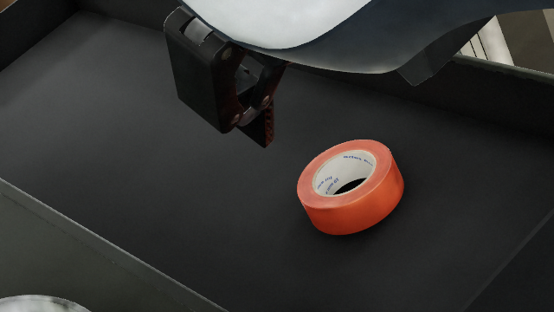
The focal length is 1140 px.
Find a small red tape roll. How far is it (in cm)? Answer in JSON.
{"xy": [341, 207], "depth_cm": 57.0}
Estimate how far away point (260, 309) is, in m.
0.567
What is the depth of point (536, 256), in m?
0.474
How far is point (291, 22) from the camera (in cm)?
23.2
